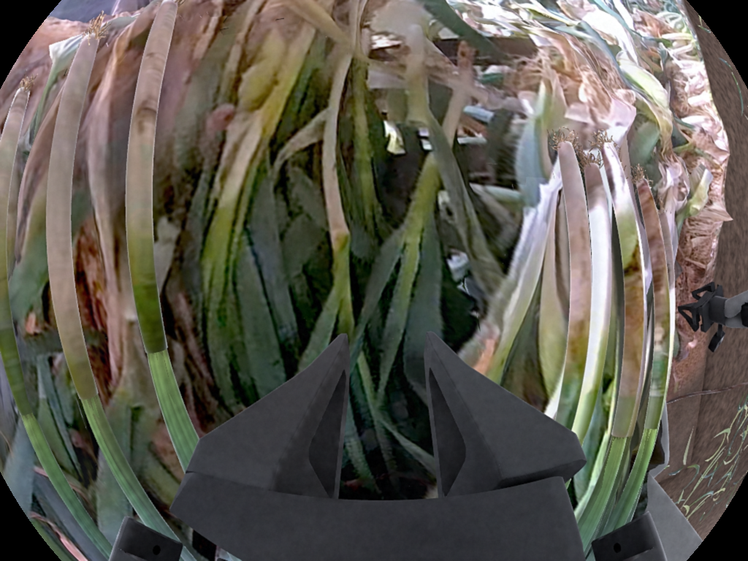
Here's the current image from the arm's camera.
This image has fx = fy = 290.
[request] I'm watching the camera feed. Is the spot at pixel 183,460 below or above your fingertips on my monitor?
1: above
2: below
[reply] 2
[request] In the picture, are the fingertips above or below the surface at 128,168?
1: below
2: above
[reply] 1
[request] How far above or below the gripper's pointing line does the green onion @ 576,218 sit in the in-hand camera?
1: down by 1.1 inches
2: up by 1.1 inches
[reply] 2
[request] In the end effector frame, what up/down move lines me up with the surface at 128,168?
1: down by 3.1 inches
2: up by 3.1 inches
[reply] 2
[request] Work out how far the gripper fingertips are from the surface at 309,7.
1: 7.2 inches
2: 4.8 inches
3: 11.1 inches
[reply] 3
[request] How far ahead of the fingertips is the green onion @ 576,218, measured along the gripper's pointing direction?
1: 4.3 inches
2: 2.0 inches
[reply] 1
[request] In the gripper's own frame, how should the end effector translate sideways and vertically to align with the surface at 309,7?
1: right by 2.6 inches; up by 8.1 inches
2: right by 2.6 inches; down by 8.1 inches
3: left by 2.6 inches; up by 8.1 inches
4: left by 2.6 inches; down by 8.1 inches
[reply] 3
